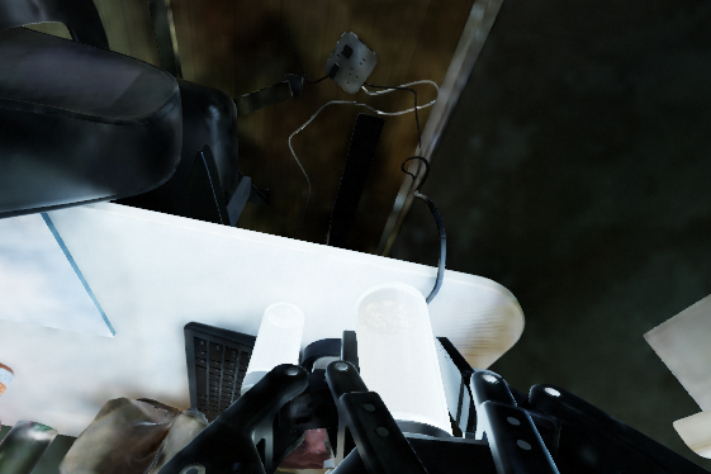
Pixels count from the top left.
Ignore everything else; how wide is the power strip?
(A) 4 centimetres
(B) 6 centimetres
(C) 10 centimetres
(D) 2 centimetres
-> C
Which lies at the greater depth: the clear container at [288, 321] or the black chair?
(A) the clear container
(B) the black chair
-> A
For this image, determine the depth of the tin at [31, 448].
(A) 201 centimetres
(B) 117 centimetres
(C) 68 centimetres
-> C
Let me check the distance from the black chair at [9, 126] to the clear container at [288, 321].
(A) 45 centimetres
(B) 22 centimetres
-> B
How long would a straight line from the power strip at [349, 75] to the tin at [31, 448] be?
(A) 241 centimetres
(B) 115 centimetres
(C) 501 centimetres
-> B
